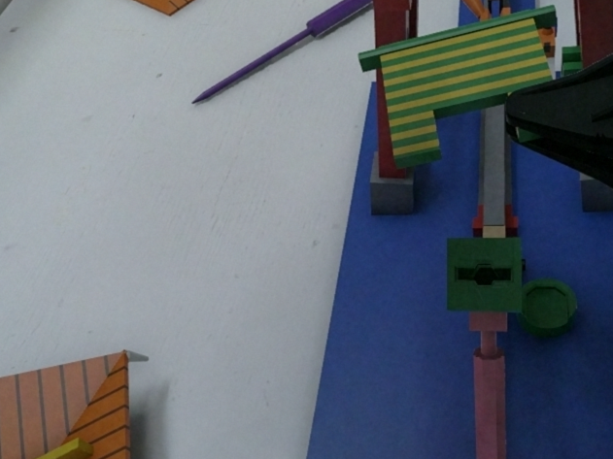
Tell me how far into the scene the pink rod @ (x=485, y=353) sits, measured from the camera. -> 31.0 cm
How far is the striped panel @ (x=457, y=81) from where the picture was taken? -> 32.1 cm
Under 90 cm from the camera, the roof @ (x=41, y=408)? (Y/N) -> Y
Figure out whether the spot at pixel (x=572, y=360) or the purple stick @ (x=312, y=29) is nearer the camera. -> the spot at pixel (x=572, y=360)
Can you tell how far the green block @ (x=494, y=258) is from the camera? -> 25.6 cm
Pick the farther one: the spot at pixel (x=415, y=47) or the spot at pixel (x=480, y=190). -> the spot at pixel (x=480, y=190)
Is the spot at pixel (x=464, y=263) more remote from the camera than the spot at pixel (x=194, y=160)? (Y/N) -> N
